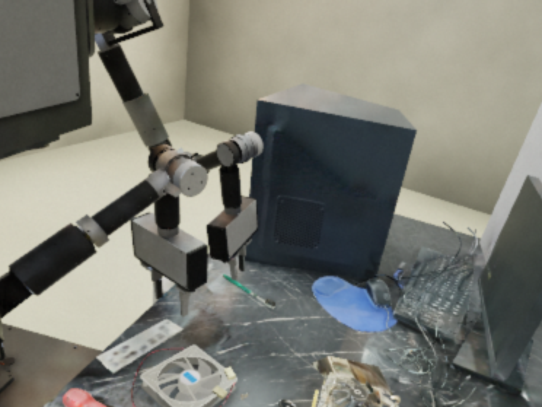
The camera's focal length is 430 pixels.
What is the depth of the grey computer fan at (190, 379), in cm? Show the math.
Actual size ≈ 12.1 cm
Edges: (159, 403), (215, 361)
Size in the image = √((215 - 159)² + (403 - 361)²) = 70 px
Distance from the camera = focal length · actual size / size in the image = 430 · 12.1 / 70 = 74.3 cm
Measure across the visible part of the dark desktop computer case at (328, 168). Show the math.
Actual size ≈ 48.7 cm
Edges: (314, 271), (339, 93)
Size in the image = √((339 - 314)² + (271 - 93)²) = 180 px
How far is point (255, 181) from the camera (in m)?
1.054
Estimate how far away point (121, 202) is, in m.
0.619
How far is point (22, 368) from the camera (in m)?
1.165
